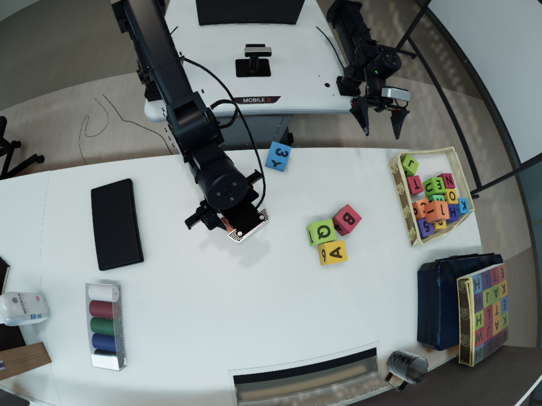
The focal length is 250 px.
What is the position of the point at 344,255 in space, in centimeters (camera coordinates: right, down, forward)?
(16.6, 11.8, 54.9)

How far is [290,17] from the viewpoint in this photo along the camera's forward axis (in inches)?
31.00

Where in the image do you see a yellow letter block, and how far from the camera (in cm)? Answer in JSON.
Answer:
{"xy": [327, 252], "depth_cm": 54.6}

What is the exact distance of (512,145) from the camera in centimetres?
102.8

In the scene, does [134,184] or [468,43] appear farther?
[468,43]

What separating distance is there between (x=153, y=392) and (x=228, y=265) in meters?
0.379

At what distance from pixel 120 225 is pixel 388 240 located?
678 mm

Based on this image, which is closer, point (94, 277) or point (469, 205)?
point (94, 277)

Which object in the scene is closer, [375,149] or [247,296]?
[247,296]

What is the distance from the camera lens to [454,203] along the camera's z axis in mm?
645

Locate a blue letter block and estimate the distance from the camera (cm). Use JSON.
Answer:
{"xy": [276, 157], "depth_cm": 59.6}

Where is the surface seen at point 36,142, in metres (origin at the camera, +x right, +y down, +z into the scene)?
(-1.763, -0.455, 1.287)

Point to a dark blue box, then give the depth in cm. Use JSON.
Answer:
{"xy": [439, 275], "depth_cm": 52.6}

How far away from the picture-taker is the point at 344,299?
0.569m

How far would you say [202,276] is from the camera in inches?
21.35

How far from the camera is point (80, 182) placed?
558 millimetres

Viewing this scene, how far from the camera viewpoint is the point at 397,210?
660 millimetres

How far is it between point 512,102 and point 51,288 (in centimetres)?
228.0

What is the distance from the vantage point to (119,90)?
4.901 ft

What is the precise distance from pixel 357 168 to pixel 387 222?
171mm
